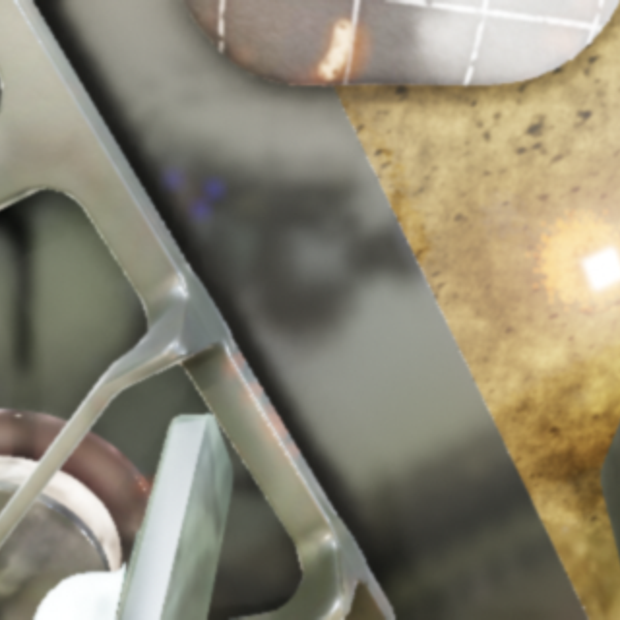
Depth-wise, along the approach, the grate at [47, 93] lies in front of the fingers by 0.098 metres.
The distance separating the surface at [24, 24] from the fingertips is 0.151 metres.
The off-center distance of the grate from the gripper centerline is 0.100 metres left.
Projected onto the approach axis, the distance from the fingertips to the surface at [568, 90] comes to 0.143 metres.
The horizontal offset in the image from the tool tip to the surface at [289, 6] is 0.034 metres left.
